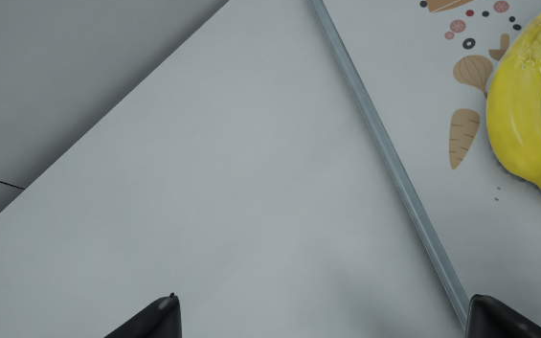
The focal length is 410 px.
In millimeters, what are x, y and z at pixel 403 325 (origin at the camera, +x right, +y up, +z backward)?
(88, -103, -268)

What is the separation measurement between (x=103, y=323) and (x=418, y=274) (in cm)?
23.9

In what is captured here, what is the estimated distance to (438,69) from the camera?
30.1 cm

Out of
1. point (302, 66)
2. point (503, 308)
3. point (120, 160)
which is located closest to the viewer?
point (503, 308)

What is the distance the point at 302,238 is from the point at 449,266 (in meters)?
0.104

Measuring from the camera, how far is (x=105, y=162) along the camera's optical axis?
376 mm

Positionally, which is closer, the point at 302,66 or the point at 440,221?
the point at 440,221

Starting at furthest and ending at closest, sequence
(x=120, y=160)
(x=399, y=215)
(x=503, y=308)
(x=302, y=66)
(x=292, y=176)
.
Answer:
(x=120, y=160) → (x=302, y=66) → (x=292, y=176) → (x=399, y=215) → (x=503, y=308)

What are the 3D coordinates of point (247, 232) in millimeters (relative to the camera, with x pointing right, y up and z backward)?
(-17, -48, -319)

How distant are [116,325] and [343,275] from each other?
17.7 centimetres

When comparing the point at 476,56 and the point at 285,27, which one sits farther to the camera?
the point at 285,27

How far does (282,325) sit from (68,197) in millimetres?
218

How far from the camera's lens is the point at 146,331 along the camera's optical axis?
0.323 ft

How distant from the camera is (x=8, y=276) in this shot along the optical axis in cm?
36.9

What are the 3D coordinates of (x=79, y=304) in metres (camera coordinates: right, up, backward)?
(-0.148, -0.107, -0.341)

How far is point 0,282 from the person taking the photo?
1.209ft

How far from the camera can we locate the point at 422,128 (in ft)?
0.955

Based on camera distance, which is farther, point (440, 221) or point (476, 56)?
point (476, 56)

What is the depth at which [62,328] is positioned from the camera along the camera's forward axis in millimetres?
339

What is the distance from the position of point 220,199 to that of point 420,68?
0.186 m

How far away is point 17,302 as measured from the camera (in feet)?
1.175

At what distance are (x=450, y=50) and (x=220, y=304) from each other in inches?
10.10

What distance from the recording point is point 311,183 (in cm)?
31.6
